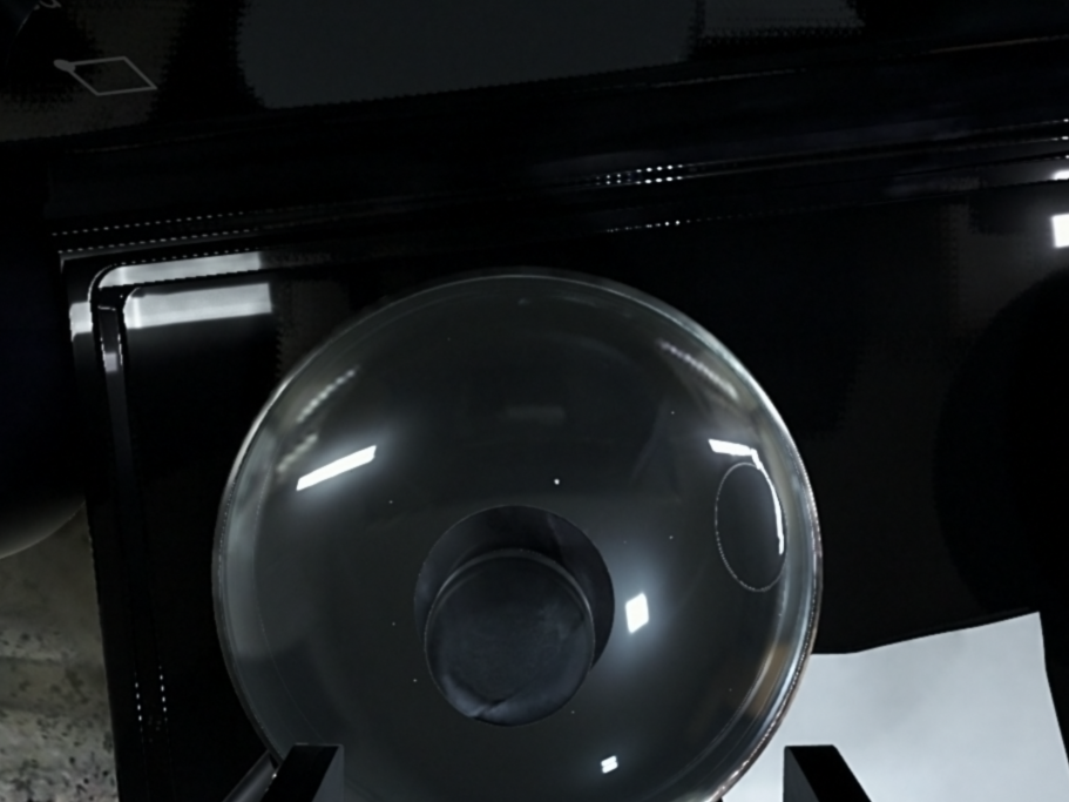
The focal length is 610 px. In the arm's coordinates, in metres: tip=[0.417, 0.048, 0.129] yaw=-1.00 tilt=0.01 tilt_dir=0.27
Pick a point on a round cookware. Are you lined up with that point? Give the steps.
Round cookware: at (462, 492)
Going straight down, the gripper lands at: (561, 637)
Gap right in the image ≈ -0.027 m
Gap up in the image ≈ 0.029 m
Image right, in the arm's axes = (cos(yaw), sin(yaw)) = (cos(-1.00), sin(-1.00)) = (0.540, -0.841)
Image up, in the arm's axes = (-sin(yaw), cos(yaw)) = (0.841, 0.540)
Move = gap right · image right + gap up · image up = -0.027 · (0.540, -0.841) + 0.029 · (0.841, 0.540) = (0.010, 0.038) m
Goal = tip + move = (0.417, 0.048) + (0.010, 0.038) = (0.427, 0.086) m
Length of the move = √(0.010² + 0.038²) = 0.039 m
Lined up (within 0.02 m)? 0.039 ≥ 0.02, so no
